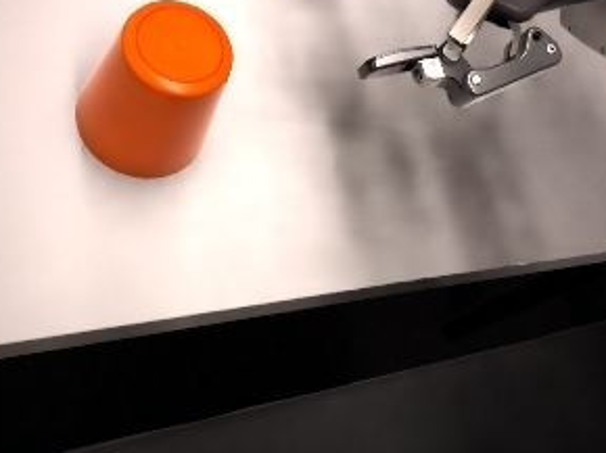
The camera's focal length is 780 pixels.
Does the orange cup near (143, 107) measure less than 3.2 centimeters from side to side? Reply YES or NO. -> NO
how long the orange cup near (143, 107) is, in cm? Digits only. -> 10.5
Depth reading at the orange cup near (143, 107), in cm? Digits only. -> 39.4
